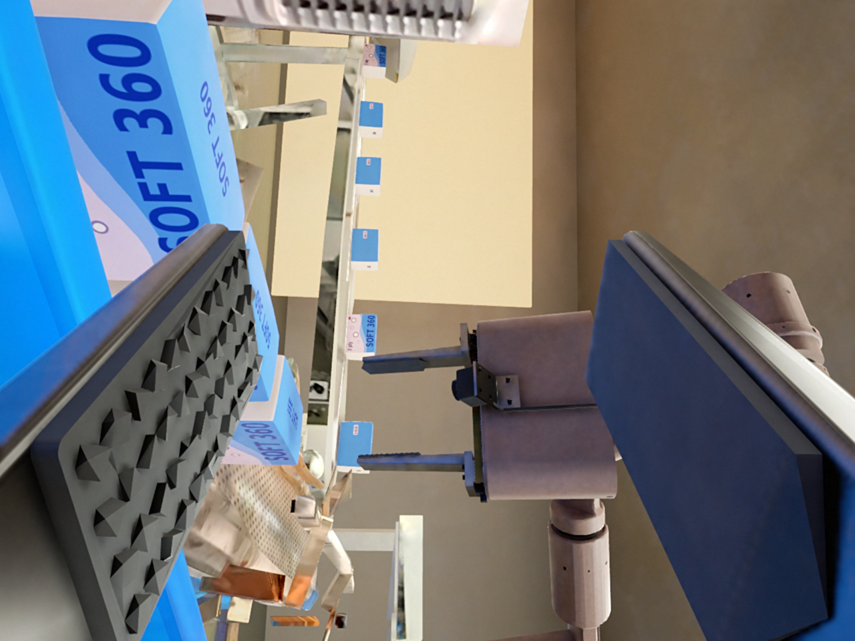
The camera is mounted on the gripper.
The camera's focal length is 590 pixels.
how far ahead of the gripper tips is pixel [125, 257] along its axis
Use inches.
About 7.1 in.
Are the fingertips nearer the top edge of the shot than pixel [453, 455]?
Yes.
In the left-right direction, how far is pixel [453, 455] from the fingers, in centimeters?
2.4 cm right to line up with pixel [453, 455].
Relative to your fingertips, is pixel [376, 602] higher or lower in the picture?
Pixel [376, 602] is lower in the picture.
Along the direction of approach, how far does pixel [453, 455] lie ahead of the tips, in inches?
10.8 in.
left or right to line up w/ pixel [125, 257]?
left
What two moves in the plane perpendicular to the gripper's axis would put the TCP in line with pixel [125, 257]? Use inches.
The gripper should go 5.5 in left and 2.3 in down.
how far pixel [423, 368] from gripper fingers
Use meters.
Something like 0.424 m.
